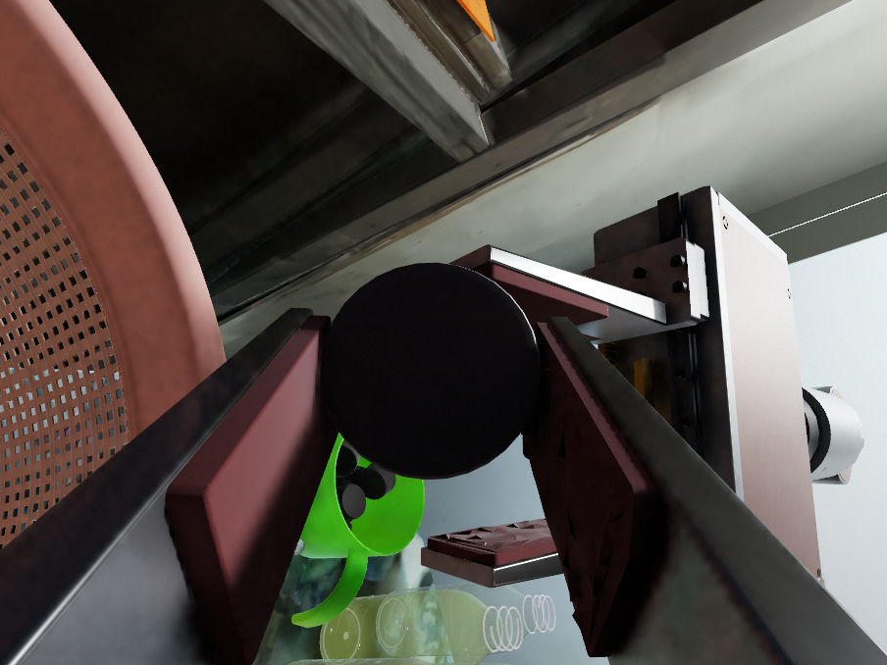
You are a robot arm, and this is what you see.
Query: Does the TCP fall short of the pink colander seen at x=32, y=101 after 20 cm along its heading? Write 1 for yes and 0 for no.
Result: 0
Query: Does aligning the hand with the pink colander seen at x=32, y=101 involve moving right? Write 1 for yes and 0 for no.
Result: 0
